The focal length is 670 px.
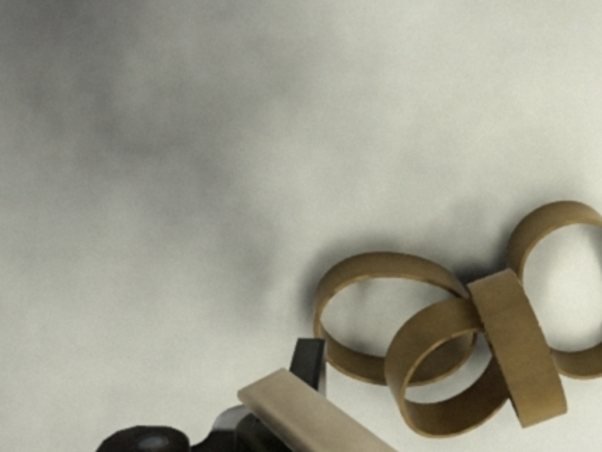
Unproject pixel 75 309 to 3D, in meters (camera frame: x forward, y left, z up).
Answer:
(0.191, 0.061, -0.023)

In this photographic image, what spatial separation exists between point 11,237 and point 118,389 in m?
0.05

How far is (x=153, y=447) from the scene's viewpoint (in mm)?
109

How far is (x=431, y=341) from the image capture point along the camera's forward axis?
16.3 centimetres

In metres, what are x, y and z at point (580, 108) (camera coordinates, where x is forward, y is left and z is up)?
(0.165, -0.072, 0.030)

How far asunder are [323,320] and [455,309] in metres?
0.04

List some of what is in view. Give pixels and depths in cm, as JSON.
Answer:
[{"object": "wide brown rubber band", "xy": [512, 341], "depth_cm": 15.4}]

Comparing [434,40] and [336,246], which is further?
[336,246]

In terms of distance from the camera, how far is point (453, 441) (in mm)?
213

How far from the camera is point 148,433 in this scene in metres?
0.11

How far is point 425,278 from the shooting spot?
0.17 m

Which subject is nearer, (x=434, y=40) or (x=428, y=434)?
(x=434, y=40)

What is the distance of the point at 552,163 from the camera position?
6.77 inches

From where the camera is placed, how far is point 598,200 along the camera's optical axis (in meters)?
0.18

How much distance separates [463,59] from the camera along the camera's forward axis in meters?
0.16

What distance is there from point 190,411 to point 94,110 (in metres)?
0.09

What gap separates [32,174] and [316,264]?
2.93 inches
